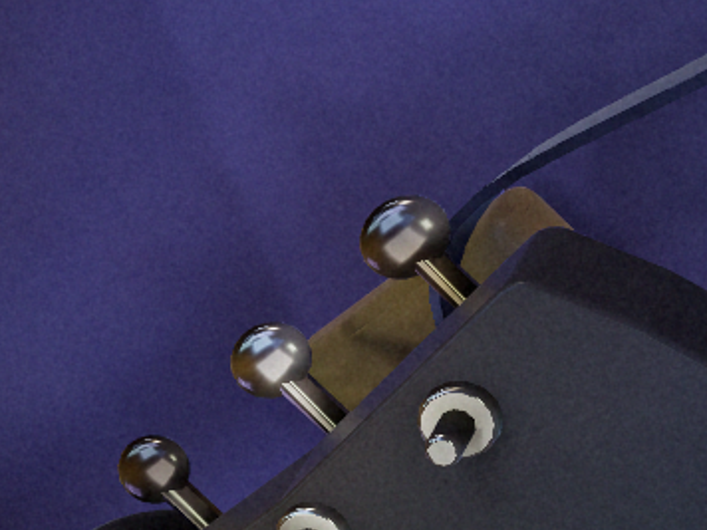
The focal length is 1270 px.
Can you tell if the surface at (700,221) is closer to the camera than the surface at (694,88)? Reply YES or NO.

NO

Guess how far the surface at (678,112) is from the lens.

278 mm

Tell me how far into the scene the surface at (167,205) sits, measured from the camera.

385 mm

